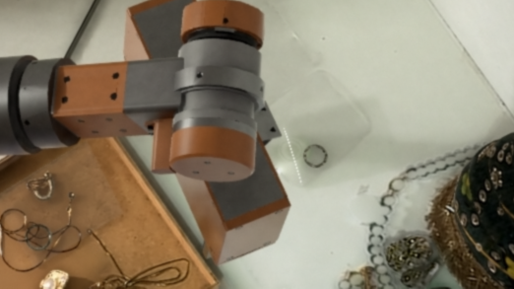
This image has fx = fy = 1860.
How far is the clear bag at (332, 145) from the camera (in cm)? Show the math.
True size ≈ 7.3 cm
Endpoints: (293, 156), (386, 130)
Size in the image = sqrt((386 - 293)^2 + (156 - 130)^2) = 97 px
Depth = focal length * true size / size in the image = 1860 * 7.3 / 97 = 140.0 cm
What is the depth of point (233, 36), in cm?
102.0
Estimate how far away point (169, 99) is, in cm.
101.5
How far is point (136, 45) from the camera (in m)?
1.20
